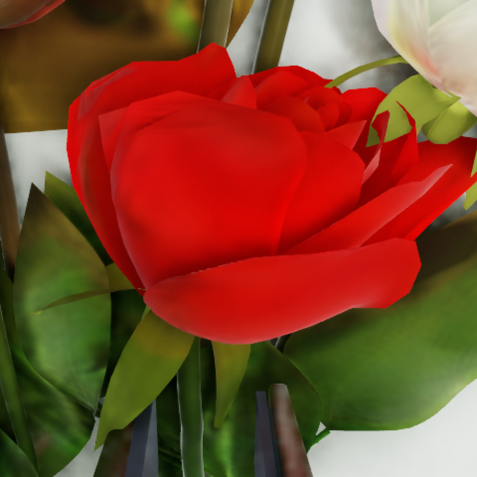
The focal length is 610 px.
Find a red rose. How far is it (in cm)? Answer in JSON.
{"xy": [171, 219], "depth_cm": 9.2}
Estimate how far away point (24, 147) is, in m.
0.14
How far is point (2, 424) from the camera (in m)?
0.16
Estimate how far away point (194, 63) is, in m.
0.11
